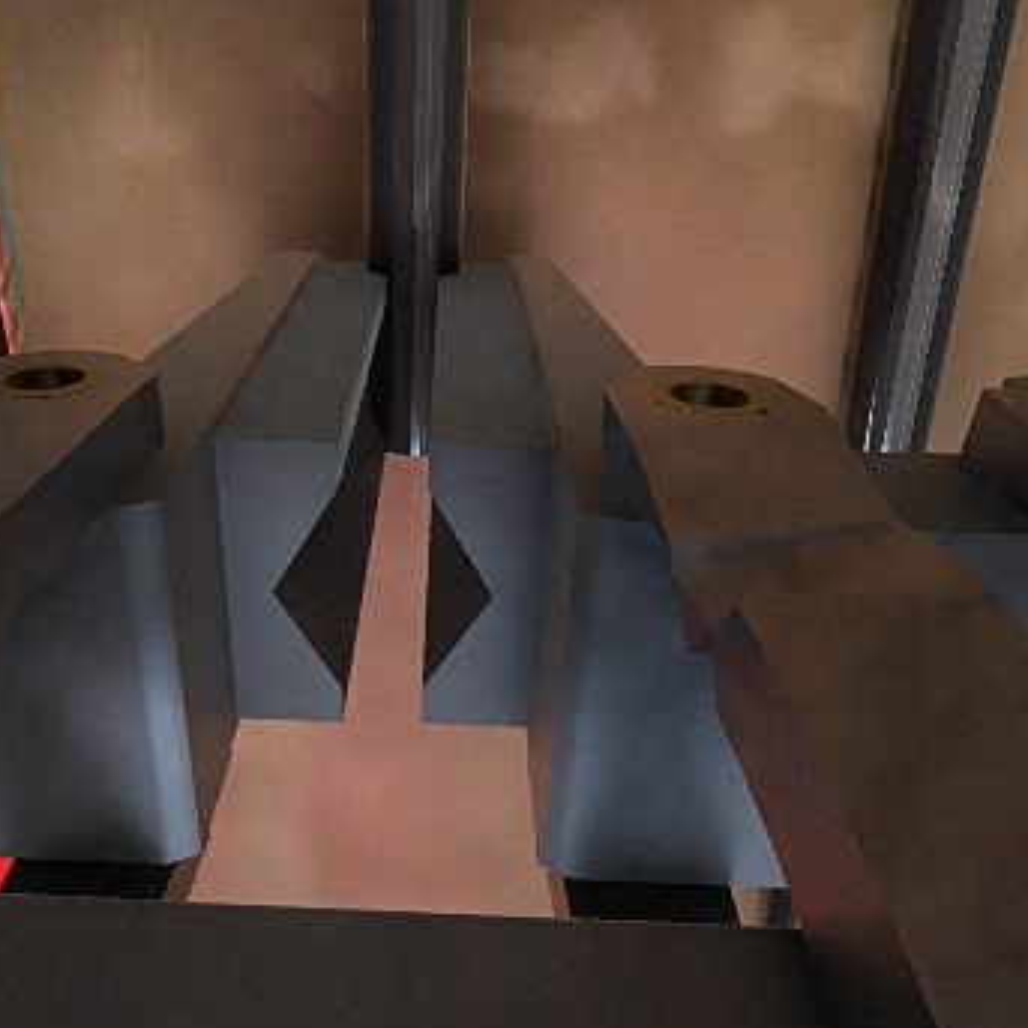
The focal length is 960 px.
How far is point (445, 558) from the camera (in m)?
0.079
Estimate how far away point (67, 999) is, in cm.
2.3
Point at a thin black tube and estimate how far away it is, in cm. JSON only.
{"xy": [894, 394], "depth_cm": 11.7}
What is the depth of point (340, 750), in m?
0.158
